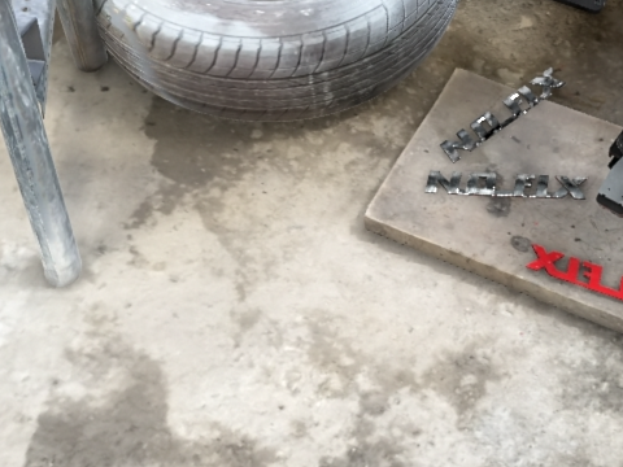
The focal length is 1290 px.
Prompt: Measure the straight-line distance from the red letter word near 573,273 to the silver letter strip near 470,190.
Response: 0.19 meters

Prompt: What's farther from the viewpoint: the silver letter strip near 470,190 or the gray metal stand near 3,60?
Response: The silver letter strip

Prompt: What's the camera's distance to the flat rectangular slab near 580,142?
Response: 1.79 meters

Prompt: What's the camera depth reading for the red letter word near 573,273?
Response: 1.67 meters

